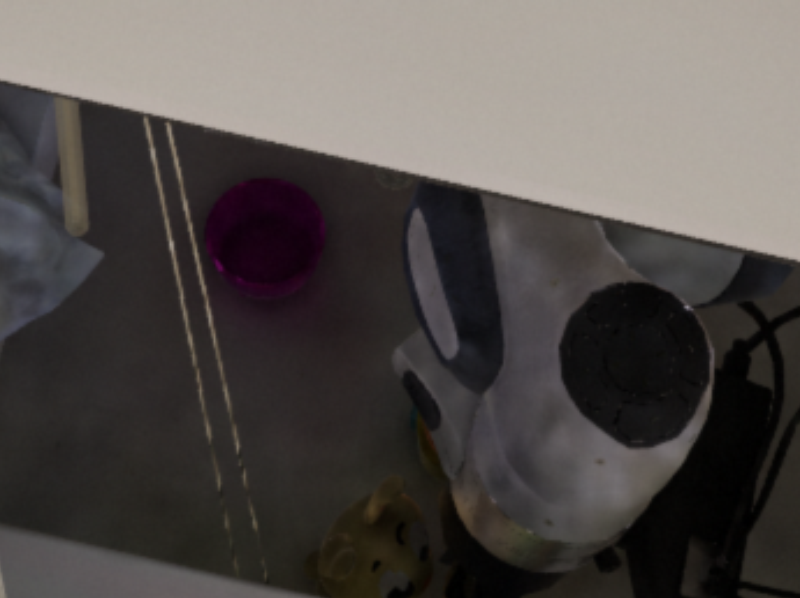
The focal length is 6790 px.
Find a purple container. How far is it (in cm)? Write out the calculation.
Position in the image: (251, 219)
Edges: (204, 238), (324, 238)
Size in the image = 324 - 204 = 120 px
True size ≈ 5.9 cm
Distance from the camera = focal length · true size / size in the image = 6790 · 5.9 / 120 = 333.8 cm
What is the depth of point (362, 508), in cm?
320.4
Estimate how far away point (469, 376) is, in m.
3.01
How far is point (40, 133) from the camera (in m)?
3.15
